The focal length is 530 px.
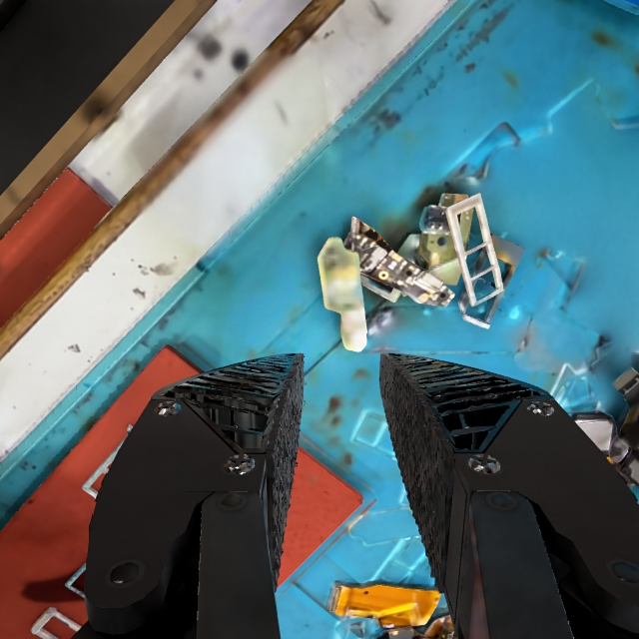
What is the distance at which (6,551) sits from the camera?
0.703 ft

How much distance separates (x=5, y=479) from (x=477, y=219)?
21.2 cm

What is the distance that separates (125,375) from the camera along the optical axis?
0.206m

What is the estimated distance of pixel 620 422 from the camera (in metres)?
0.222

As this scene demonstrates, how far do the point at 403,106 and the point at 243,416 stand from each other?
136 millimetres

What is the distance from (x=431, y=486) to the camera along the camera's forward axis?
9.5cm

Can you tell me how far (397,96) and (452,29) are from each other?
1.11 inches

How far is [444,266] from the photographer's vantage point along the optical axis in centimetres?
19.5

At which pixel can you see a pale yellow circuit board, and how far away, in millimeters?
(339, 264), 191 millimeters

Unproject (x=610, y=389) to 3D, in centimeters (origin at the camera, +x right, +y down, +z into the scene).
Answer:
(11.9, 2.9, 21.8)

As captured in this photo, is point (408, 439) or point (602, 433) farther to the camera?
point (602, 433)

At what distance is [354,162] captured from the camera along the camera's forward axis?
0.191m

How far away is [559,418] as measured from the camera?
95mm

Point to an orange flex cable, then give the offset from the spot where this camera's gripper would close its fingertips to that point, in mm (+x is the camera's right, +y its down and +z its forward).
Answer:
(349, 600), offset (7, 109, 79)

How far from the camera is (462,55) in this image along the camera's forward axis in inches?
7.25

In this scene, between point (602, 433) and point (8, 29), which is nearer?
point (602, 433)

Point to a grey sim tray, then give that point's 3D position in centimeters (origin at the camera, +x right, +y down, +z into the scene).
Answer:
(503,254), at (6.9, -2.4, 19.9)

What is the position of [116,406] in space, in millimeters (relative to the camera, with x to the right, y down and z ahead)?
(-77, 33, 203)

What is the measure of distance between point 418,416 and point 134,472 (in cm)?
5.3

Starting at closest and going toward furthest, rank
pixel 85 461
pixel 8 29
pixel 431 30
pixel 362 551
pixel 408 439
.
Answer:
pixel 408 439 < pixel 431 30 < pixel 85 461 < pixel 362 551 < pixel 8 29
